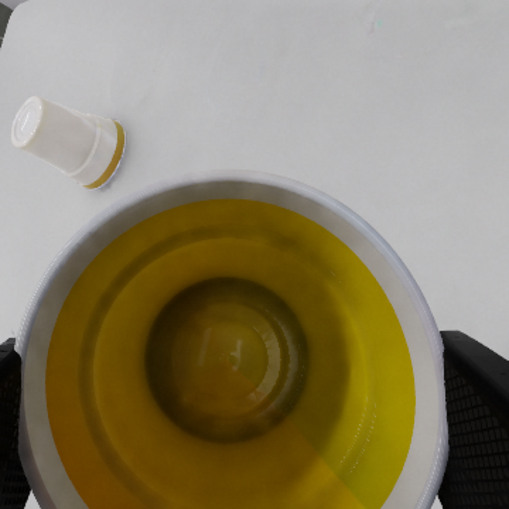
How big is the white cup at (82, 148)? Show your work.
Actual size ≈ 9.7 cm
Opposite edges: (11, 128), (121, 160)
Size in pixels = √((121 − 11)² + (160 − 128)²) = 115 px
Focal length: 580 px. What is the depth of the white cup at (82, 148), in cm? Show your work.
Depth = focal length × actual size ÷ size in pixels = 580 × 9.7 ÷ 115 = 48.9 cm
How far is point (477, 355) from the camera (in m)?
0.091
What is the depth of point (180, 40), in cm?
51.9
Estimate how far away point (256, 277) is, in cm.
16.9
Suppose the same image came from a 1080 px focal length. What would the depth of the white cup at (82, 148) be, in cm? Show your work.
Depth = focal length × actual size ÷ size in pixels = 1080 × 9.7 ÷ 115 = 91.1 cm
